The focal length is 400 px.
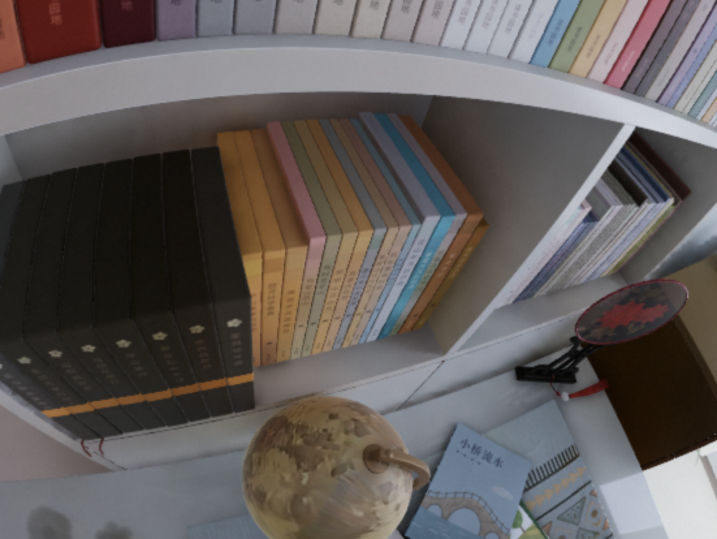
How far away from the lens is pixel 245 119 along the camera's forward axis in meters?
0.392

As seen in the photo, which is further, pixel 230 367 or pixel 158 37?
pixel 230 367

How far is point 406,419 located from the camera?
0.656 meters

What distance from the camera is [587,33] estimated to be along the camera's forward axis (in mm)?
177

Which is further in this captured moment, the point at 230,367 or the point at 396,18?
the point at 230,367

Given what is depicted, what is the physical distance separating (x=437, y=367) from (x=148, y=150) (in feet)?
1.550

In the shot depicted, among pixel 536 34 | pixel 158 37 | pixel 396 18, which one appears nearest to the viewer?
pixel 158 37

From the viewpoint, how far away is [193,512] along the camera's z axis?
0.488 meters

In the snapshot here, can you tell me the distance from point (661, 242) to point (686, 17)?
58.8 centimetres

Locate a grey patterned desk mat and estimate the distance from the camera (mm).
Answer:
[582,520], 580 mm

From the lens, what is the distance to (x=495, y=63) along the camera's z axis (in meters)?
0.170

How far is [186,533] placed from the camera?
465 millimetres

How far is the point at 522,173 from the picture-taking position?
34.8cm

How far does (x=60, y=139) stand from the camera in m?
0.313

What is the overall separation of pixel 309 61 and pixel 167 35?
0.055 m

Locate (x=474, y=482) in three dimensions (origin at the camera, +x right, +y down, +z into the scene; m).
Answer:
(0.194, 0.354, 0.589)

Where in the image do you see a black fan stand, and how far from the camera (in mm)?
[527, 373], 740 mm

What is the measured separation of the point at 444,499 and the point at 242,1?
663mm

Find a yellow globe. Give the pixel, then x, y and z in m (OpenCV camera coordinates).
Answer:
[296, 479], at (-0.058, 0.195, 0.337)

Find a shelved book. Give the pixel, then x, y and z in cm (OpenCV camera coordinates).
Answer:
(230, 332), at (-9.0, 4.4, 27.3)

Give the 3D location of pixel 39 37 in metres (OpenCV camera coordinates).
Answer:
(-0.112, -0.083, 0.094)
